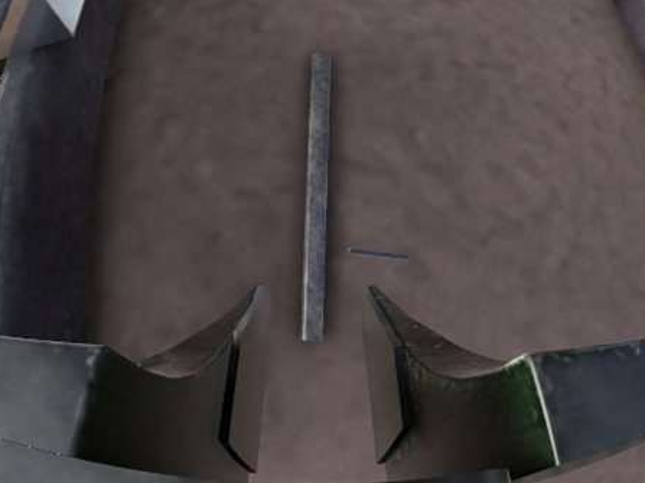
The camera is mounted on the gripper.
Measured along the approach axis, the fingertips are short of the thin gray metal rod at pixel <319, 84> by 11 centimeters.
Relative to the gripper, point <375, 13> is on the right.
The side-to-side move that centers the gripper on point <156, 287> is 8 centimeters left.
In the left-right direction, point <426, 270> is displaced from the claw by 6 centimeters right.
